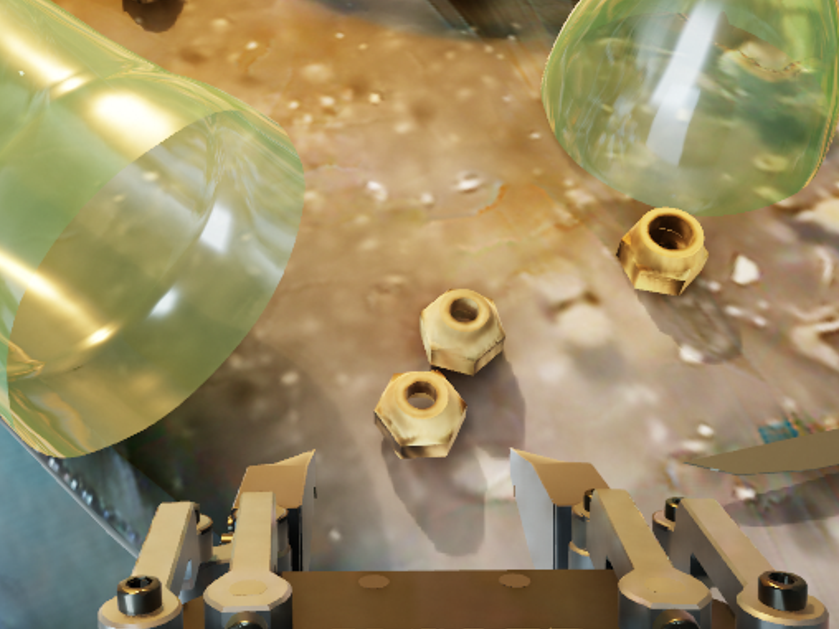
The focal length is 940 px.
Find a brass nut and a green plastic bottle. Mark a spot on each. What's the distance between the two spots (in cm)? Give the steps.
Brass nut: pixel (448, 415), depth ≈ 27.3 cm
Green plastic bottle: pixel (33, 127), depth ≈ 22.4 cm
Difference across the image ≈ 13.0 cm
Depth difference = 27.3 - 22.4 = 4.9 cm
Total distance = sqrt(difference across the image^2 + depth difference^2) = sqrt(13.0^2 + 4.9^2) = 13.9 cm
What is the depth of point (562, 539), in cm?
16.8
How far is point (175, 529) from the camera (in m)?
0.138
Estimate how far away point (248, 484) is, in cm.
18.2
